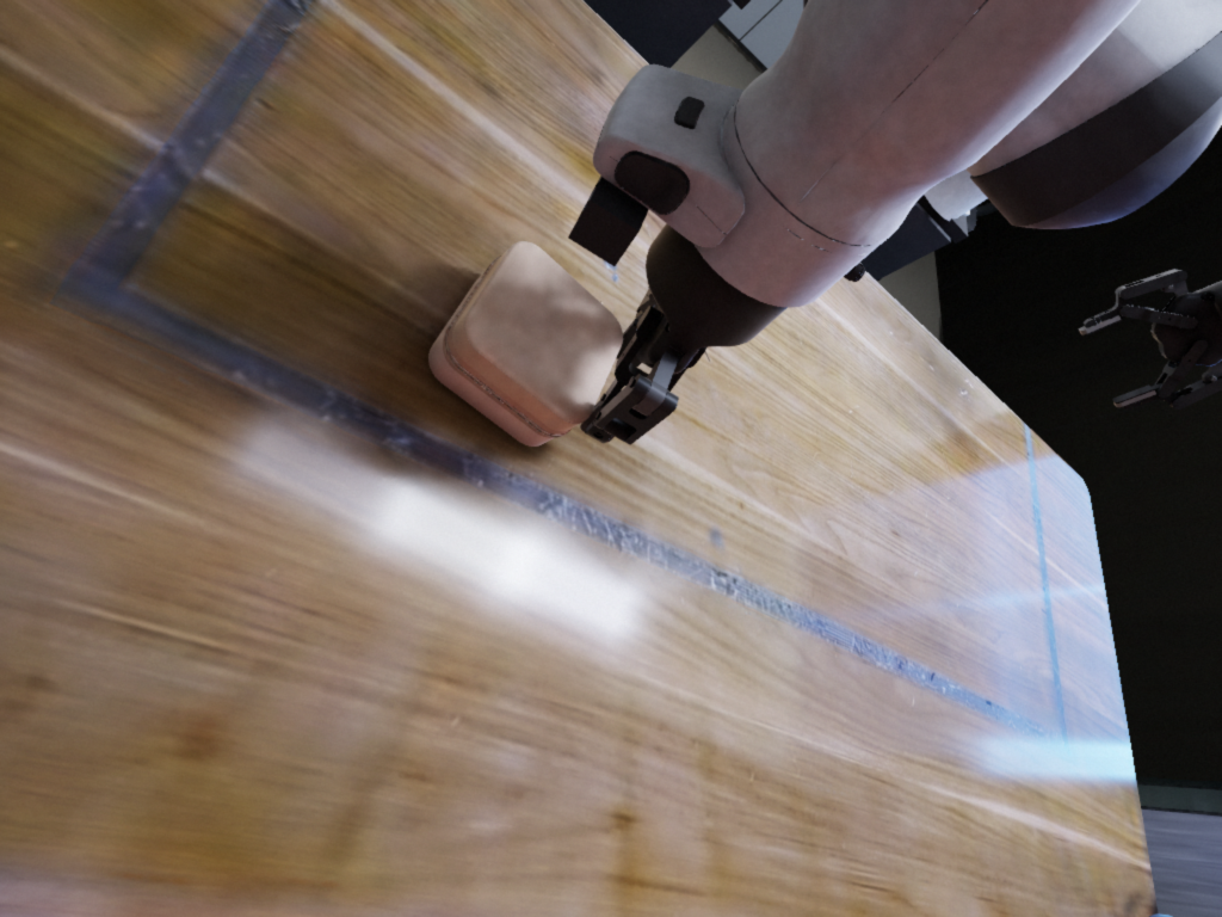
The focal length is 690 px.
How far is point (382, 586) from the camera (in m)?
0.371
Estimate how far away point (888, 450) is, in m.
0.762
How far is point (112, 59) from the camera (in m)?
0.360
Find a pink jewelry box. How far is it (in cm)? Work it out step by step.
Pixel: (517, 361)
Opposite edges: (465, 296), (598, 397)
Size in pixels = sqrt((598 - 465)^2 + (397 - 296)^2) = 167 px
True size: about 10.3 cm
Depth = focal length * true size / size in pixels = 690 * 10.3 / 167 = 42.6 cm
